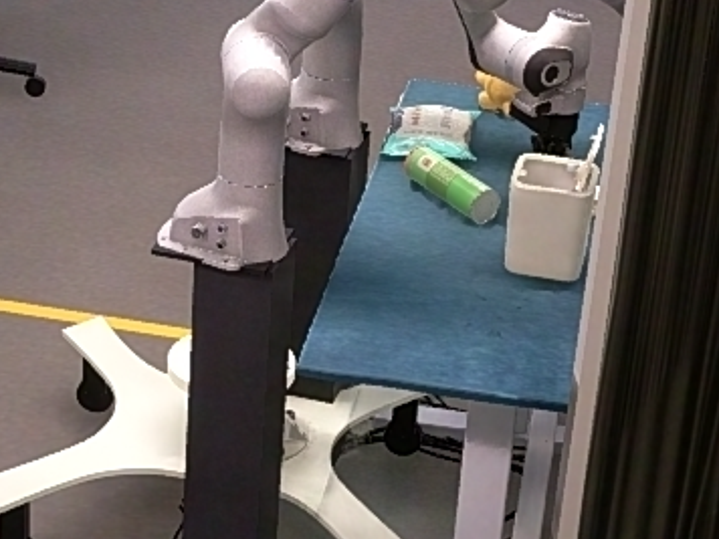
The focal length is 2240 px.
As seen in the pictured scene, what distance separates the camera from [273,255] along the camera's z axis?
3.81m

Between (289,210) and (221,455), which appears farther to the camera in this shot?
(289,210)

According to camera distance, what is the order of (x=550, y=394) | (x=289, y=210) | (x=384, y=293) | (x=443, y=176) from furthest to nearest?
(x=289, y=210), (x=443, y=176), (x=384, y=293), (x=550, y=394)

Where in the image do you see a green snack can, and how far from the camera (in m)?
(463, 194), 3.995 m

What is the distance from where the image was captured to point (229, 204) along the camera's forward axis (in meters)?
3.77

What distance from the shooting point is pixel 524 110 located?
398.0 cm

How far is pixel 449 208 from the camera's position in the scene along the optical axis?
4.05m

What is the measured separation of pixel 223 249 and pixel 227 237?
26mm

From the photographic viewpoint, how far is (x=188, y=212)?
380.2cm

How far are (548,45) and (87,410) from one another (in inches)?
54.95

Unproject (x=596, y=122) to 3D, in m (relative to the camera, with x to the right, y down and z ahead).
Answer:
(0.473, -0.294, 4.454)

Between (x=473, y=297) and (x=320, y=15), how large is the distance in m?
0.54

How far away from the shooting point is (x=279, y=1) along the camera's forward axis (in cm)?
362.7

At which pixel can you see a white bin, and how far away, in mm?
[550,239], 3795 mm

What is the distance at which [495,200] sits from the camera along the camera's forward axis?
13.145 ft

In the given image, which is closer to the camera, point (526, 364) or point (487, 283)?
point (526, 364)

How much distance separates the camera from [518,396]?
3.48m

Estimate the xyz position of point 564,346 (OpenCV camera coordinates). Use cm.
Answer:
(33.2, 12.4, 362.8)

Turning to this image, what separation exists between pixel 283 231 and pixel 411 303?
0.27 metres
